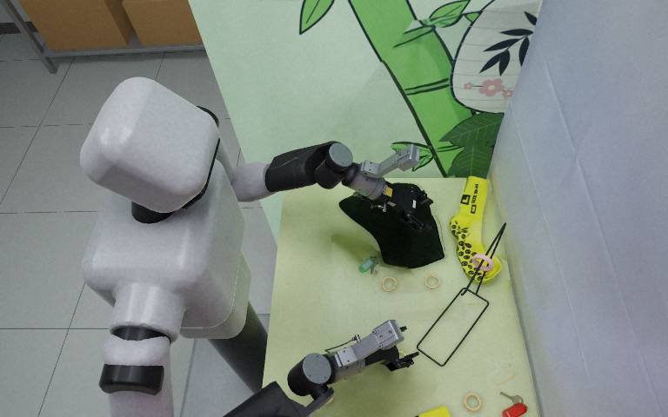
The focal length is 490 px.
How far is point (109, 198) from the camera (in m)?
0.795
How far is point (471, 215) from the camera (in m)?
1.324
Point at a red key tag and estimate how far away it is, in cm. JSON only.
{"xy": [517, 408], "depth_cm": 104.8}
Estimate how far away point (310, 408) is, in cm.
87.4
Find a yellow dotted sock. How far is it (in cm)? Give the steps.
Location: (460, 223)
Edge pixels: (450, 228), (481, 228)
Apparent size = 481 − 450 = 31 px
Real size ≈ 8.0 cm
Distance = focal length × real size ÷ apparent size = 490 × 8.0 ÷ 31 = 126.5 cm
